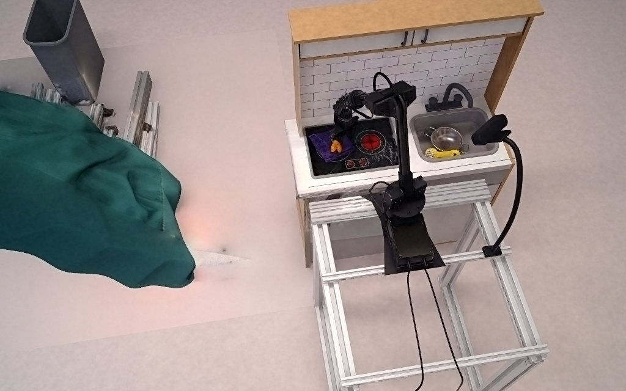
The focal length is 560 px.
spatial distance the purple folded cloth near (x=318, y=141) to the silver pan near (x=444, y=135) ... 0.41 m.
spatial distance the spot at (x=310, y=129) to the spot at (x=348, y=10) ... 0.43 m.
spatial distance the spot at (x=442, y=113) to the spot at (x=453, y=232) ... 0.47 m.
